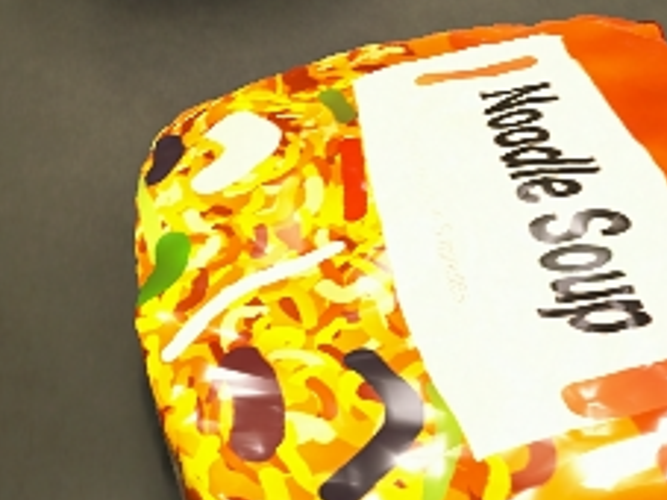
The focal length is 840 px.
I wonder if the orange noodle packet near [633, 401] is further away from the camera than the spot at pixel [518, 192].
A) No B) Yes
A
Is the spot at pixel [465, 230] in excess of 28 cm from the lens?
A) Yes B) No
B
Find the distance between the orange noodle packet near [633, 401] and the spot at pixel [465, 230].
A) 9.5 cm B) 4.7 cm C) 39.1 cm D) 19.2 cm
B
What's the distance from my viewpoint to the spot at pixel [486, 286]?
A) 148.0 cm B) 16.4 cm C) 34.2 cm D) 71.1 cm
B
